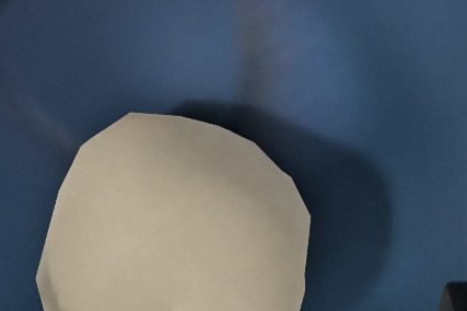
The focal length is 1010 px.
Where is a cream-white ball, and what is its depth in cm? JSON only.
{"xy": [160, 218], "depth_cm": 9.9}
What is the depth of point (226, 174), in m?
0.105
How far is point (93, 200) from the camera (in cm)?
10.2
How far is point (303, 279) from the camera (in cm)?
10.9
